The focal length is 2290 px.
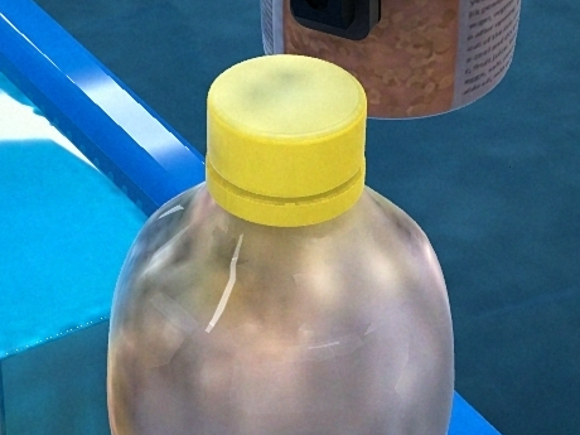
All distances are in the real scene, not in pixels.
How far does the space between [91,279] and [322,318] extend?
0.331 feet

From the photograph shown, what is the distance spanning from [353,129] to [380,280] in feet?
0.101

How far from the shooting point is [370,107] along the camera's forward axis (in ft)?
1.927

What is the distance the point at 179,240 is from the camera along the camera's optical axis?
0.431 meters

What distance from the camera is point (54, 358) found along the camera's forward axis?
49.4 centimetres

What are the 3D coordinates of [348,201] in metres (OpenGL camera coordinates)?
(0.011, 0.003, -0.422)

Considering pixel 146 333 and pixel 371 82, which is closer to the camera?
pixel 146 333

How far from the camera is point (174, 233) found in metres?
0.433

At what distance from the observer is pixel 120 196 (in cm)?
53.3

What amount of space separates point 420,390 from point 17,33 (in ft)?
0.867

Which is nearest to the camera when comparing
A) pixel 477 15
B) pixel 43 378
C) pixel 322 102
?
pixel 322 102

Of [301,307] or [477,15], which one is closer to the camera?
[301,307]

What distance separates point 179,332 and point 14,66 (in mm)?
252

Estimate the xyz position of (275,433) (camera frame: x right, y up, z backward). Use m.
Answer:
(-0.003, -0.040, -0.423)

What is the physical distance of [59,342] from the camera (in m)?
0.492

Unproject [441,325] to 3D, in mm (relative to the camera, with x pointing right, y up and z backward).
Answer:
(29, -21, -437)

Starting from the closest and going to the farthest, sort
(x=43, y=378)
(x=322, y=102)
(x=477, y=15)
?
1. (x=322, y=102)
2. (x=43, y=378)
3. (x=477, y=15)

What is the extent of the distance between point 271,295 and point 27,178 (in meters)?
0.133

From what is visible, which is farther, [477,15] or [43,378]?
[477,15]

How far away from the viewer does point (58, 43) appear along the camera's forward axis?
2.154ft

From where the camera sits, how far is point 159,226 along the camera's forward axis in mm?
440

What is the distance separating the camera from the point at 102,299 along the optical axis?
1.645ft
